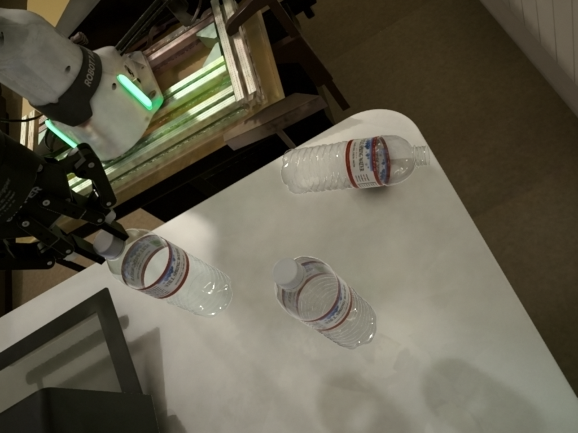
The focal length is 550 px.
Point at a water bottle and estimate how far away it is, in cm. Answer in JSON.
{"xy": [160, 256], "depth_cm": 56.5}
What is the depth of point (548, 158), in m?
1.41
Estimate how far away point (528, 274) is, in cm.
131.5
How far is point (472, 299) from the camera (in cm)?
61.0
